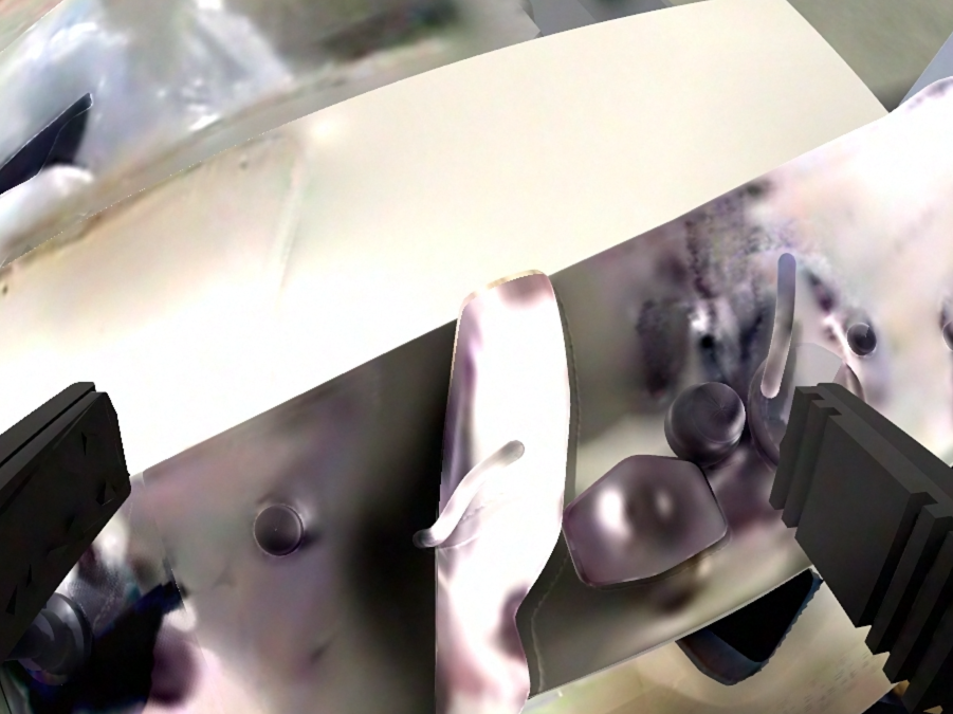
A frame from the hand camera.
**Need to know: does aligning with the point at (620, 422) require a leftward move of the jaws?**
no

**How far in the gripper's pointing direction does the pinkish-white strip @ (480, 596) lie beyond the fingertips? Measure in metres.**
0.024 m

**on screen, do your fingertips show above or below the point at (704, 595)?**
above

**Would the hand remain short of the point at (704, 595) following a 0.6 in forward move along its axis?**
yes

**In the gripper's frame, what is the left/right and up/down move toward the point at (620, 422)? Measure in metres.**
0.034 m right / 0.023 m down

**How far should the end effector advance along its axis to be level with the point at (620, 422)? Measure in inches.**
2.1 in

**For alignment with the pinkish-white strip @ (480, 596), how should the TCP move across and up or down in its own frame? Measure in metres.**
0.004 m right / 0.044 m down

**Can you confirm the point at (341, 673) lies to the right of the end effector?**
no

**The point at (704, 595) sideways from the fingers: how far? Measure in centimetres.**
5.1 cm right

